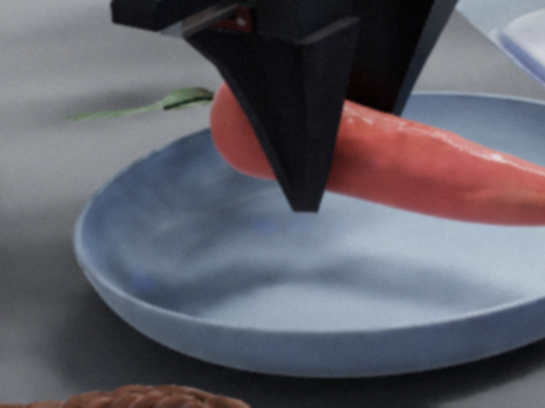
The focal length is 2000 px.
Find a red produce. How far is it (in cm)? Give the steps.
Pixel: (422, 157)
Edges: (450, 220), (470, 140)
Size in the image = √((470 - 450)² + (220 - 140)²) = 82 px
True size ≈ 2.6 cm
Distance = focal length · true size / size in the image = 2000 · 2.6 / 82 = 63.4 cm
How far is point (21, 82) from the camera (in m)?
0.89
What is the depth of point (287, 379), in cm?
60.9
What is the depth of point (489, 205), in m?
0.62
